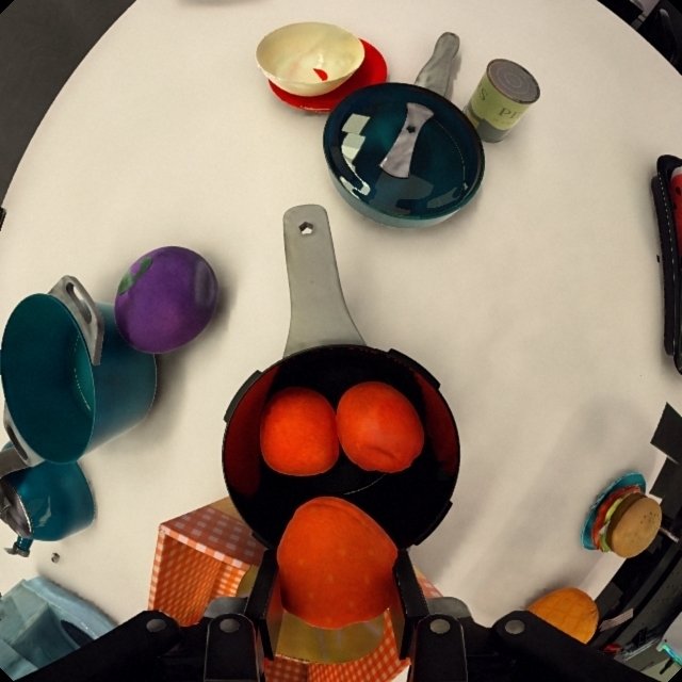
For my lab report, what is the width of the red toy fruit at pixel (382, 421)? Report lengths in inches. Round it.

The red toy fruit at pixel (382, 421): about 2in.

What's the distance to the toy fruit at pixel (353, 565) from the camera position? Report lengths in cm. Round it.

It's roughly 8cm from the lens.

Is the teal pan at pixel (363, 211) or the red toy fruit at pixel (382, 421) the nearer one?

I'd say the red toy fruit.

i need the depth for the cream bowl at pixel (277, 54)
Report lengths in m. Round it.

Around 0.19m.

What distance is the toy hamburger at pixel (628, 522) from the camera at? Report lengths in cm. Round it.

Around 18cm.

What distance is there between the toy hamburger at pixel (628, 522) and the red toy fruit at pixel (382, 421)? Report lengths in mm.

Estimated: 275mm.

